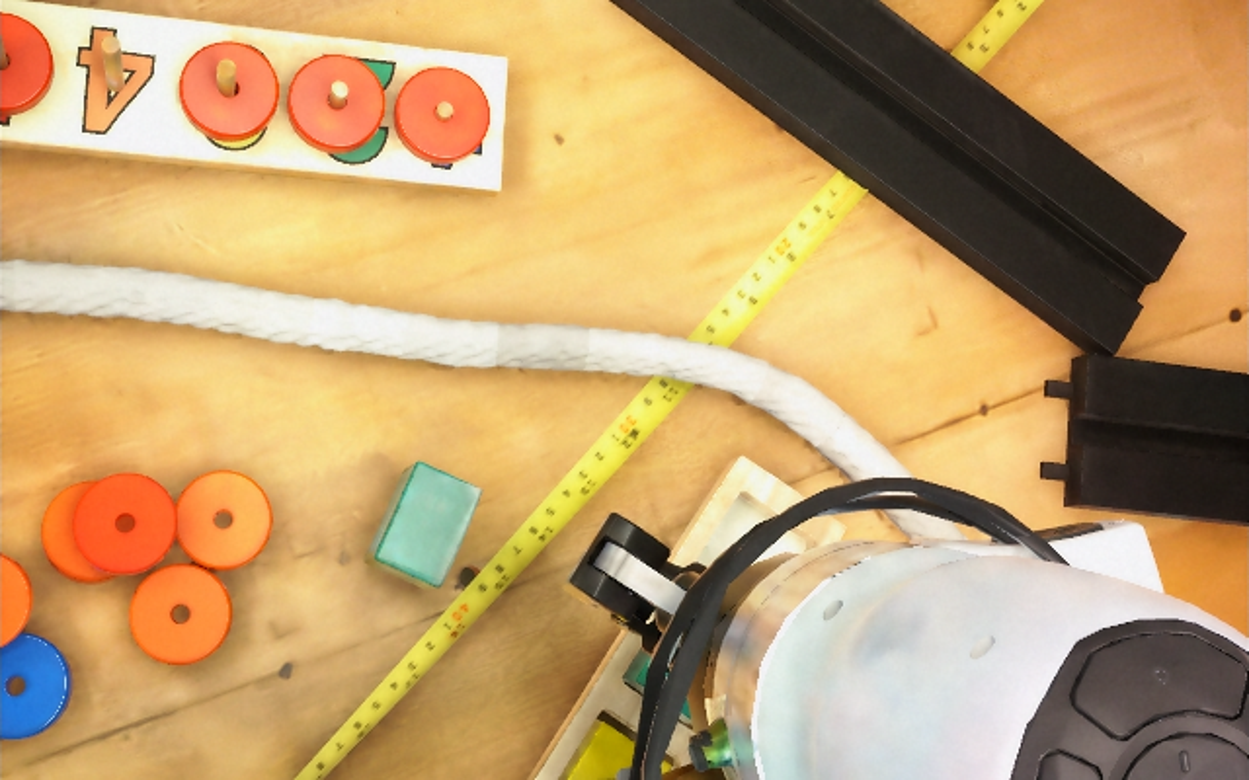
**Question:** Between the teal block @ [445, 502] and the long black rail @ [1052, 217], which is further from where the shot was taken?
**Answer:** long black rail

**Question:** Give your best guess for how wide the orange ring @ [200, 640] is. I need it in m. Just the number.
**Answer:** 0.04

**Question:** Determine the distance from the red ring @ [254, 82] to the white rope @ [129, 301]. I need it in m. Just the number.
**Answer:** 0.09

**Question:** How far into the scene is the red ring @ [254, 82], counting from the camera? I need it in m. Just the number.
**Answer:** 0.69

